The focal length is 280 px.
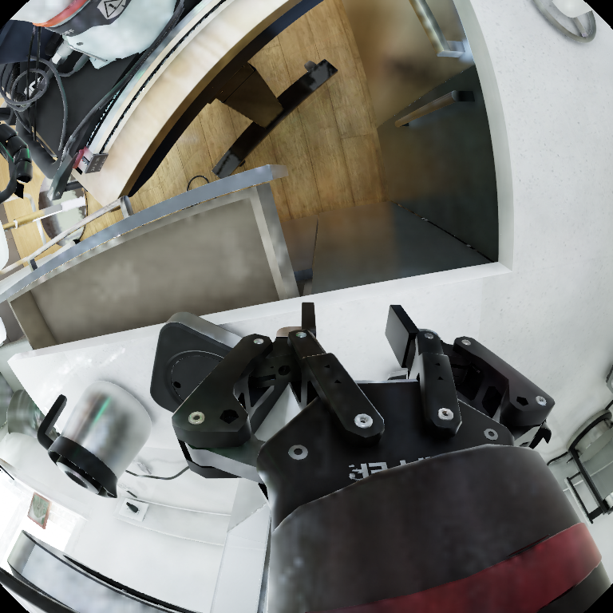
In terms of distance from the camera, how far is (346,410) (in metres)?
0.077

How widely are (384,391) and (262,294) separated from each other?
0.424m

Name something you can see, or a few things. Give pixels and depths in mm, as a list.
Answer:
- steel carafe (114, 437): 355 mm
- drawer (100, 286): 514 mm

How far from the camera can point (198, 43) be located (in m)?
0.270

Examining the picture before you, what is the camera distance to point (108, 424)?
35.8 centimetres

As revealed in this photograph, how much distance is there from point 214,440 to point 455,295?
31.8 cm

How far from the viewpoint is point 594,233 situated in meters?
0.247

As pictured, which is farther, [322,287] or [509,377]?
[322,287]

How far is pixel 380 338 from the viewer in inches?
13.54

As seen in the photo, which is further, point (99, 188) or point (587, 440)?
point (587, 440)

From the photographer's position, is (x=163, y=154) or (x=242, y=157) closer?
(x=163, y=154)

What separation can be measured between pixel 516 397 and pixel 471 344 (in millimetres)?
40

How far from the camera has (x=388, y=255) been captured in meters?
0.466

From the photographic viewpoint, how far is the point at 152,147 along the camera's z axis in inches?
14.25

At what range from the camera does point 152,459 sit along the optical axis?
1.791ft

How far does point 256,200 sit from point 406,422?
0.332 m

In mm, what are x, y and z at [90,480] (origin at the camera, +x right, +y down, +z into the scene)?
(-335, 271, 292)

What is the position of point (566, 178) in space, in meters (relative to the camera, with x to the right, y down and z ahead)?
(0.324, -0.160, 0.224)
